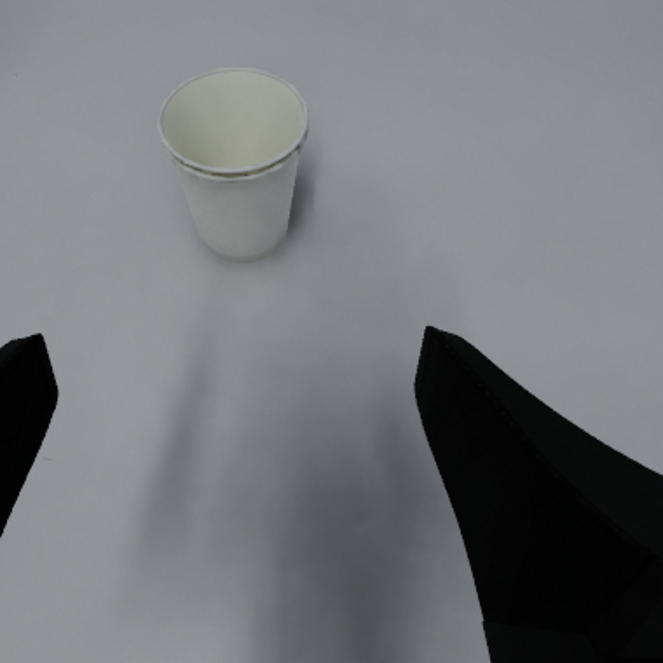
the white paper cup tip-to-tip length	9.9 cm
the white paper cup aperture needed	6.6 cm
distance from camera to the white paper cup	29.0 cm
